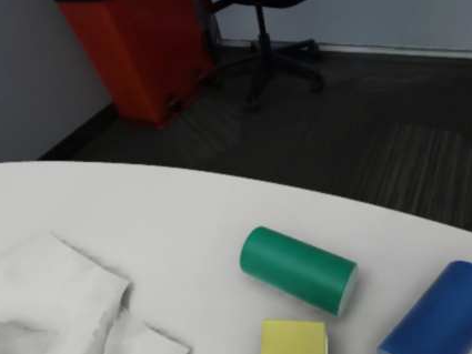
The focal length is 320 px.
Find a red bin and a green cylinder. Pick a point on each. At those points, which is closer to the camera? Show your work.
Red bin: pixel (153, 59), depth ≈ 146.9 cm
Green cylinder: pixel (263, 252), depth ≈ 17.3 cm
Comparison: 17.3 < 146.9
Answer: green cylinder
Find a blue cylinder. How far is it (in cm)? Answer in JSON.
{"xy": [459, 329], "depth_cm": 13.4}
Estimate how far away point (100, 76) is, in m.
1.500
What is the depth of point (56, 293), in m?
0.198
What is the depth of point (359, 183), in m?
1.184
